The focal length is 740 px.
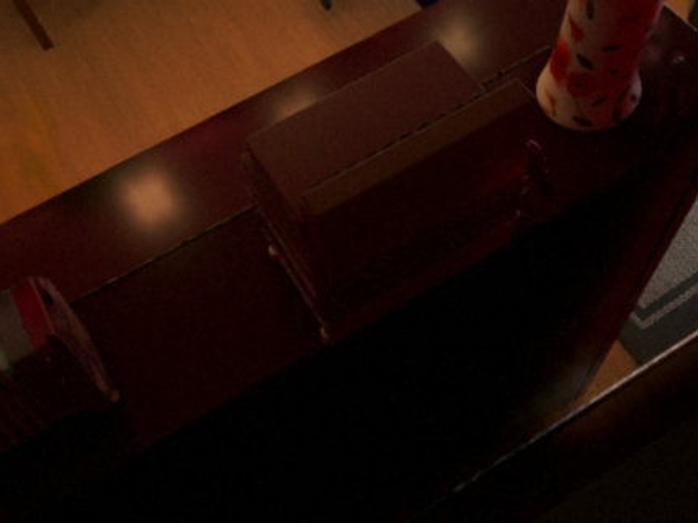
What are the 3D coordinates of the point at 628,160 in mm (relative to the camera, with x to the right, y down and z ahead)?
(356, -128, 956)

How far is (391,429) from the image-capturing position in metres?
1.334

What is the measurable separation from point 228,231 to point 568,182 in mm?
440

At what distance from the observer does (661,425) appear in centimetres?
206.9

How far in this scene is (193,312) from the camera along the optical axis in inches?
36.02

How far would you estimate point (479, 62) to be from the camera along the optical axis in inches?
41.66

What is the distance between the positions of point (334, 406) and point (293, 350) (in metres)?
0.234

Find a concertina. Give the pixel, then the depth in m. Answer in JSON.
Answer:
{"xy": [31, 383], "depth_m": 0.754}

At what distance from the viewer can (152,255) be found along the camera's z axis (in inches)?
37.80

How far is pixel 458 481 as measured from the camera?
2.052 metres

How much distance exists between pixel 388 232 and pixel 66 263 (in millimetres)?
487

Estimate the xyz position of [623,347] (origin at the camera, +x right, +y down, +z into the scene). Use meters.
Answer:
(0.801, 0.250, 2.186)

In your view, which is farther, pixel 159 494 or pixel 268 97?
pixel 268 97

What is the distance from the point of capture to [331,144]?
0.730 m

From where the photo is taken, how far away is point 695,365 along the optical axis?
2140mm

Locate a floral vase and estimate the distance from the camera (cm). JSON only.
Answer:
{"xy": [582, 56], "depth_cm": 90.4}

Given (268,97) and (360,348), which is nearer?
(360,348)

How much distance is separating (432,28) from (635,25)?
1.082ft
